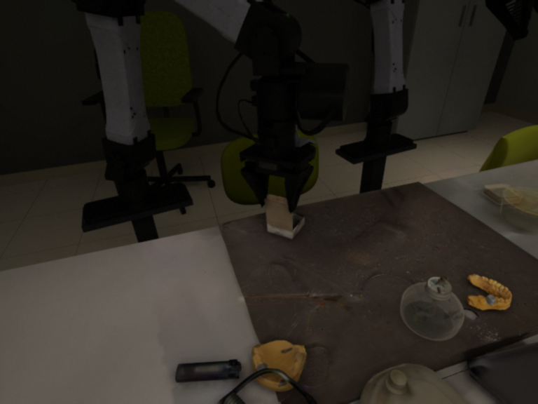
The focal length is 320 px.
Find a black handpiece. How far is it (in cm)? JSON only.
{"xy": [233, 395], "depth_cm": 33.6}
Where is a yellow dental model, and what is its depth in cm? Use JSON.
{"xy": [501, 299], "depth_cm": 42.4}
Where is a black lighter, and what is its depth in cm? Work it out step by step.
Pixel: (204, 369)
Endpoints: (175, 372), (241, 368)
Apparent span = √((241 − 175)² + (372 − 368)²) = 66 px
Real span ≈ 7.4 cm
Distance = focal length × real span ÷ apparent span = 320 × 7.4 ÷ 66 = 35.9 cm
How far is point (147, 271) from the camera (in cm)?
52.2
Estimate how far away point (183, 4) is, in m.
0.412
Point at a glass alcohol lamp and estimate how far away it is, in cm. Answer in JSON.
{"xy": [429, 320], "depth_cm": 38.2}
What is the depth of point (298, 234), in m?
0.587
